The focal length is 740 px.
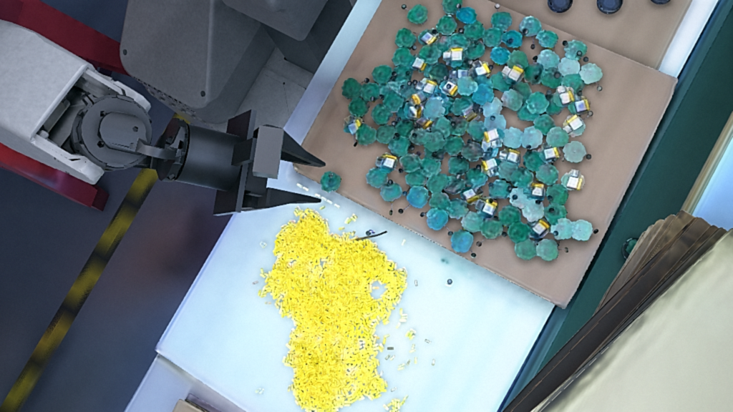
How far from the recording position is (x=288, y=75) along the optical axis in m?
1.46

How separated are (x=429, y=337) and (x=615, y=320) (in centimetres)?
50.1

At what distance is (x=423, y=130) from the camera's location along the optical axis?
87.7 centimetres

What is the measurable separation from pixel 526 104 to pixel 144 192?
111.7 cm

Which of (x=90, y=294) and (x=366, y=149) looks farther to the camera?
(x=90, y=294)

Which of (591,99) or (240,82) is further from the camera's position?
(240,82)

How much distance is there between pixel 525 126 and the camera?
86.8 cm

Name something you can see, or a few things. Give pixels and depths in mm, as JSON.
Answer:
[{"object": "dark brown layered strips", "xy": [691, 249], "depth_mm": 377}, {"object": "teal scalloped disc", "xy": [525, 187], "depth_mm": 846}]

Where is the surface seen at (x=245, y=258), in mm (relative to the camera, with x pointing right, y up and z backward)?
(-151, -66, -924)

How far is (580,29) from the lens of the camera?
0.90 meters

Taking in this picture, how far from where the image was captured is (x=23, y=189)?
1.78m

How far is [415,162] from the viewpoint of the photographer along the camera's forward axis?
873 mm

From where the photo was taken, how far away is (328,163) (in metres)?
0.90

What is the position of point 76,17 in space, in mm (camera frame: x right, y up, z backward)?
(-719, 468, -1840)

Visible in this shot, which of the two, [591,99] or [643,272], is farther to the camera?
[591,99]

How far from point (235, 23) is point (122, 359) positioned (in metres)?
0.82

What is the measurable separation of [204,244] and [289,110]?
0.42m

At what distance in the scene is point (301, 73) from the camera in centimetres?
145.7
